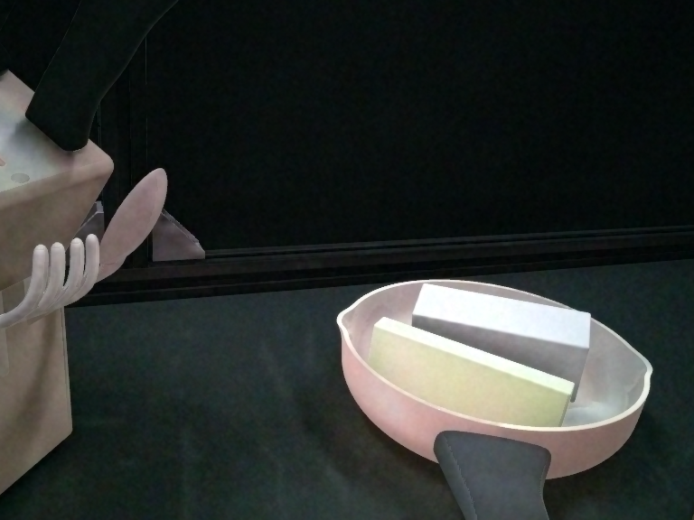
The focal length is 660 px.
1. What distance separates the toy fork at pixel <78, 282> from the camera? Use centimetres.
13.2
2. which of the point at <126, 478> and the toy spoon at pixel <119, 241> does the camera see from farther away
point at <126, 478>
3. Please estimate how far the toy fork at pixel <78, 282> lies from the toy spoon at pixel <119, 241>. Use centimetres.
4.8
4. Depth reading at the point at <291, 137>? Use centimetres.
35.5
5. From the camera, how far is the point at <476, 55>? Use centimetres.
38.1
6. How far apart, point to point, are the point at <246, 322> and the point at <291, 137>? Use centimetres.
10.4
